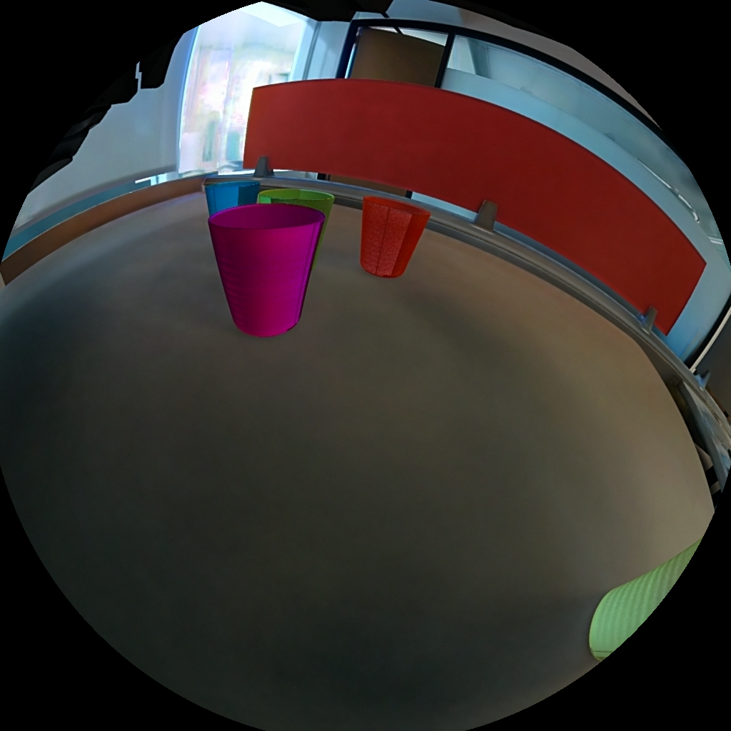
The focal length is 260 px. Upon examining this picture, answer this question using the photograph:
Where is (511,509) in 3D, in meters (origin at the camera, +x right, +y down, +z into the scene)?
(0.083, 0.082, 0.117)

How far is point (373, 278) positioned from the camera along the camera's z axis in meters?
0.281

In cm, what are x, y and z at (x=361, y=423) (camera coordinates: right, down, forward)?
(-0.2, 3.3, 14.4)

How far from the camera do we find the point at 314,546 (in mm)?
92

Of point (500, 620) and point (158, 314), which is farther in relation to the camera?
point (158, 314)

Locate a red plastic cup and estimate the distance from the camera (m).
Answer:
[395,232], 0.236 m

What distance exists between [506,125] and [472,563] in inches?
29.69

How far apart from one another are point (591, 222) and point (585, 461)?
2.097 ft

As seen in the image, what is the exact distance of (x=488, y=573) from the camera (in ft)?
0.293

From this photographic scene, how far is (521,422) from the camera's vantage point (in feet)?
0.546

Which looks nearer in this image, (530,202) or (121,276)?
(121,276)

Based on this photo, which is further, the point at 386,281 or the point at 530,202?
the point at 530,202

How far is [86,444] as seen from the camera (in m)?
0.085

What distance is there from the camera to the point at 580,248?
461 millimetres

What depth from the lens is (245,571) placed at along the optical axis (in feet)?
0.251

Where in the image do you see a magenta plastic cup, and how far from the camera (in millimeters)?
[278,268], 134 millimeters

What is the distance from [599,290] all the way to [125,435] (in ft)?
2.948

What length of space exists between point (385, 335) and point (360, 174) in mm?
598

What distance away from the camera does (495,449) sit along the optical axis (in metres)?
0.146
